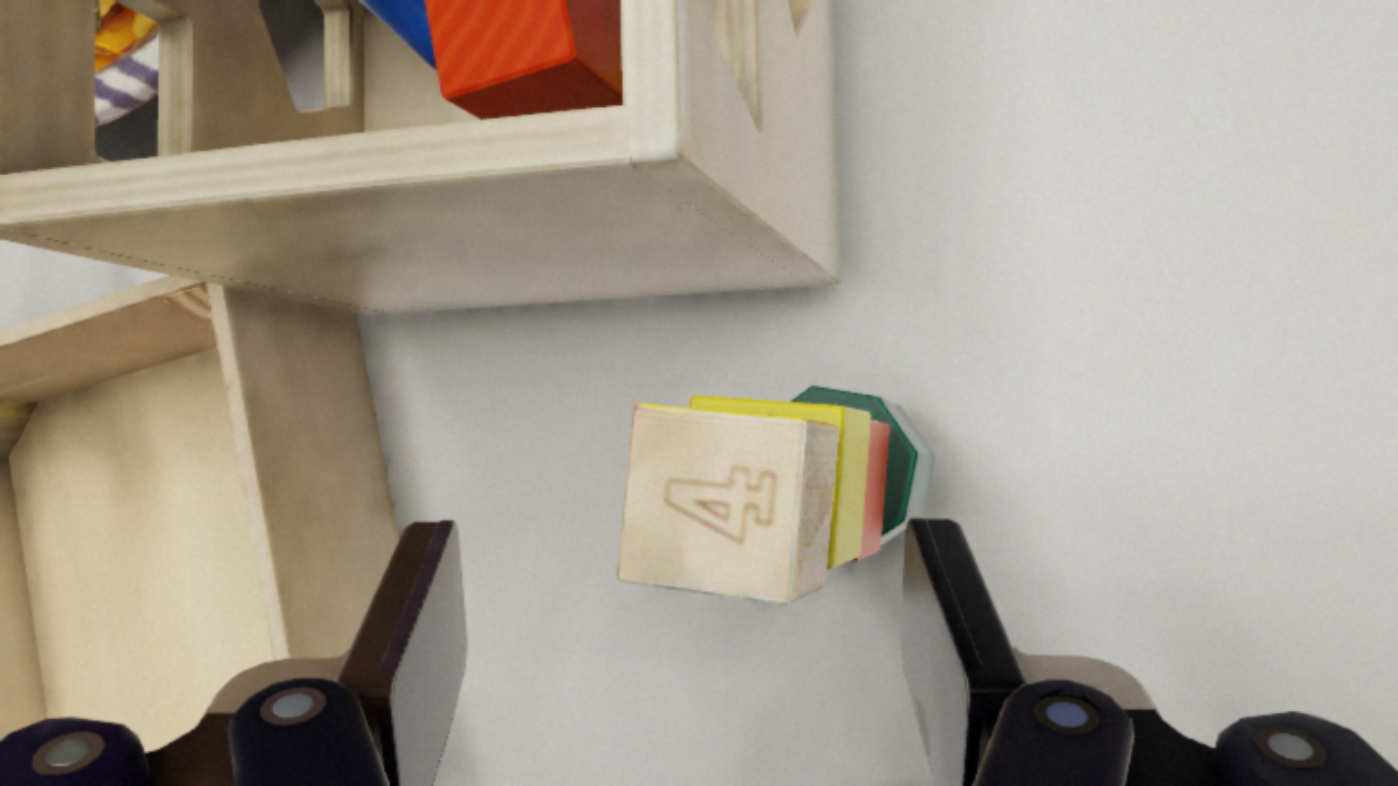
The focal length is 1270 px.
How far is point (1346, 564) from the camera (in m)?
0.289
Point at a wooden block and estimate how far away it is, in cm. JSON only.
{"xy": [772, 517], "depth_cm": 19.9}
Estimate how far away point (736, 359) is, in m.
0.333
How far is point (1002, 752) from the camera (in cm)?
11.0
